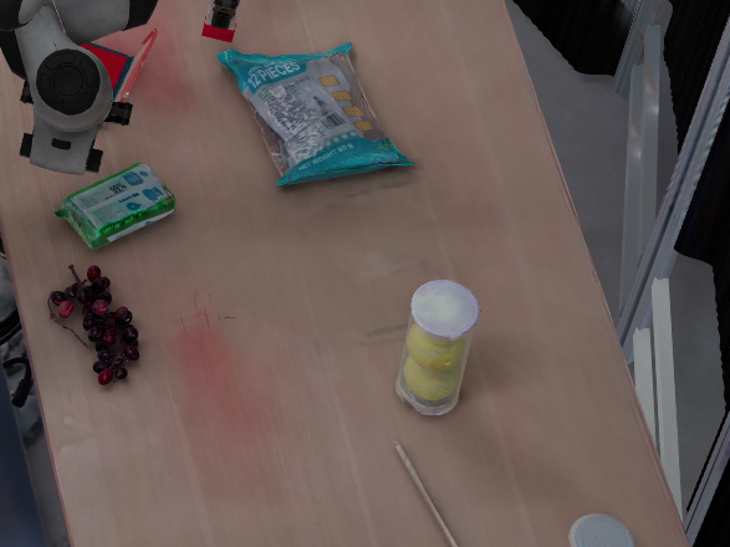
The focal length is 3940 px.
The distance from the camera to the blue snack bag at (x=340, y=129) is 16 feet.
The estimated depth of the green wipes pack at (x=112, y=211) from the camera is 15 feet.
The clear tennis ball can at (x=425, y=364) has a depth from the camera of 15 feet.
